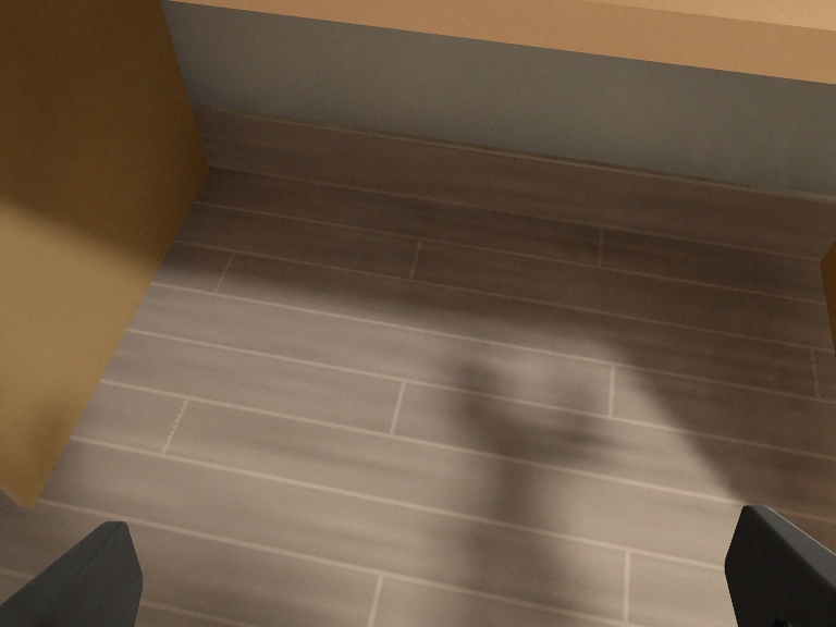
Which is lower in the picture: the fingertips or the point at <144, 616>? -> In the picture, the point at <144, 616> appears lower than the fingertips.
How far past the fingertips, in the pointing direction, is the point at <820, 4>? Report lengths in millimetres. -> 172 millimetres forward.
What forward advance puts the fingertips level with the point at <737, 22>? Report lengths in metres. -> Around 0.16 metres forward.
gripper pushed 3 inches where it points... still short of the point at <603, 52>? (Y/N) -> Y
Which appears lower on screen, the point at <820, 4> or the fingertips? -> The fingertips are lower in the image.
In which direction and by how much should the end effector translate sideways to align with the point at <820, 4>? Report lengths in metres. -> Close to 0.12 metres right.
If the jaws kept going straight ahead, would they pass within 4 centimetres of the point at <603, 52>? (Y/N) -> N
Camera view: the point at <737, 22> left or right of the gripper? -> Right.
